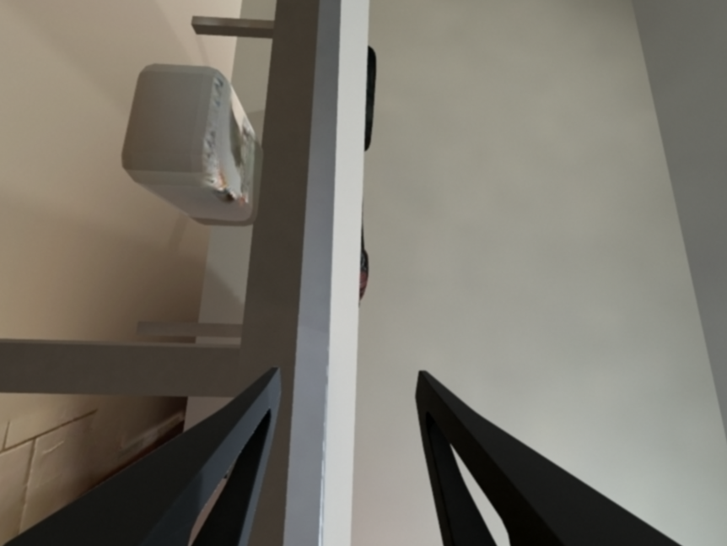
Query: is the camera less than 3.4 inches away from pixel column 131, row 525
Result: yep
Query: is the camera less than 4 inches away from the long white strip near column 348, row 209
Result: nope
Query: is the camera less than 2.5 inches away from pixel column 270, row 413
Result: nope
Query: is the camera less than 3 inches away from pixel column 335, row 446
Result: nope
